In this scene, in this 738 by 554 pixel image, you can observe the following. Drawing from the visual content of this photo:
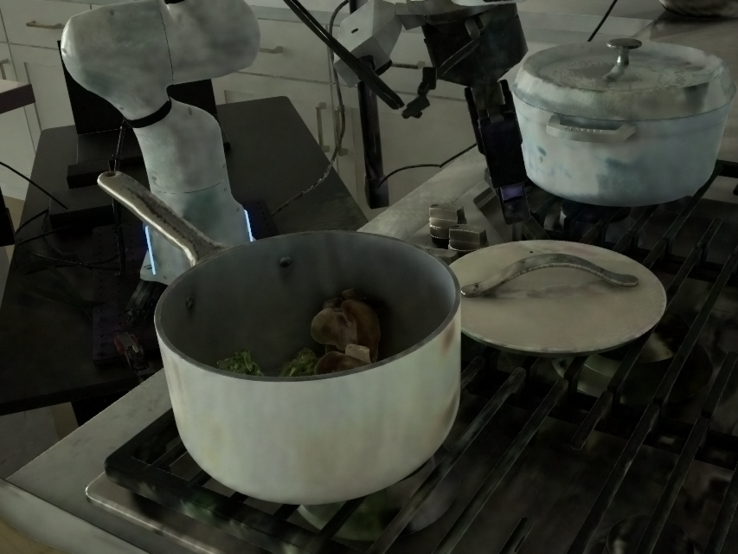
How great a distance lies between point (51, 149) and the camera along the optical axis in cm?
203.3

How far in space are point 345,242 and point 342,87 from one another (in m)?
1.909

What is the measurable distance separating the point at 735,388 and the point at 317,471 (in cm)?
41.6

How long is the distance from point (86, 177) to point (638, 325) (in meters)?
1.286

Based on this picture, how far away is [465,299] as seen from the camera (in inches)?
30.49

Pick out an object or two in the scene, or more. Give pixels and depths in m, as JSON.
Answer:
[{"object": "pot lid", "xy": [599, 307], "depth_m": 0.747}, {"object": "lidded dutch oven", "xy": [637, 161], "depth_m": 0.910}, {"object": "white saucepan", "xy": [279, 295], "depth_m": 0.690}, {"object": "dutch oven lid", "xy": [547, 73], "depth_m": 1.008}]

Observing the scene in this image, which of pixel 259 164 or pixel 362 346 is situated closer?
pixel 362 346

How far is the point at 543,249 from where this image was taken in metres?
0.851

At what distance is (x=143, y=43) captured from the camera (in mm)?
1127

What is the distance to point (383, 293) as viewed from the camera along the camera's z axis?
0.681 metres

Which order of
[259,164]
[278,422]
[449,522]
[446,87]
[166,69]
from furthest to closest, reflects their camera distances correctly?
[446,87], [259,164], [166,69], [449,522], [278,422]

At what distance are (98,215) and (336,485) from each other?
3.923ft

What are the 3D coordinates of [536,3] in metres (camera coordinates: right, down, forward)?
(0.415, -0.676, 2.183)

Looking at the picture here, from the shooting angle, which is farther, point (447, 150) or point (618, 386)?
point (447, 150)

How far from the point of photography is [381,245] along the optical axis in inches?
26.08

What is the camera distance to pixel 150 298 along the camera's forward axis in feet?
4.238

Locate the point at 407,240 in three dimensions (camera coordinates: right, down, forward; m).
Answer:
(0.044, -0.042, 1.006)

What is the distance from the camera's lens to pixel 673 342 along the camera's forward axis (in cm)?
76.2
